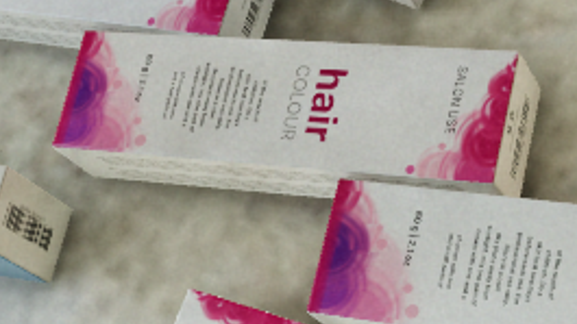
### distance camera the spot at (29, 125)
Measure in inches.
22.7

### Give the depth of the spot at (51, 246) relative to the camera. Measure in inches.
21.4

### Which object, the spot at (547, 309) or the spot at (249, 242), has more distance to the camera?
spot at (249, 242)

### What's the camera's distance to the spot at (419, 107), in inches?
18.9

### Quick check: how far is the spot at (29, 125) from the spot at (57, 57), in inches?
1.1

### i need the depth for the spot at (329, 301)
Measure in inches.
18.4

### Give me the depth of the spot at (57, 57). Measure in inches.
23.0

